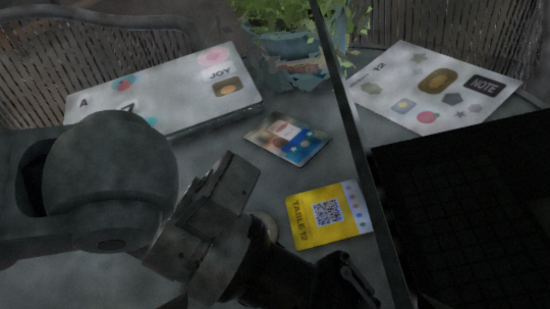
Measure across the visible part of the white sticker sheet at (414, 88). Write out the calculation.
Actual span ≈ 21.0 cm
Endpoints: (360, 70), (490, 115)
Apparent span = √((490 - 360)² + (115 - 70)²) = 138 px
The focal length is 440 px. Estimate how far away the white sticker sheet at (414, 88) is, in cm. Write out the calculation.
Distance from the camera = focal length × actual span / apparent span = 440 × 21.0 / 138 = 67.0 cm
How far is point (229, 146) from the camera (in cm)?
63.7
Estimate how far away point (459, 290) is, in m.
0.396
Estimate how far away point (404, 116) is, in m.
0.607
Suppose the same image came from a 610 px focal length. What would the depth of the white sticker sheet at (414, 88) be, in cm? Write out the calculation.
Distance from the camera = focal length × actual span / apparent span = 610 × 21.0 / 138 = 92.8 cm
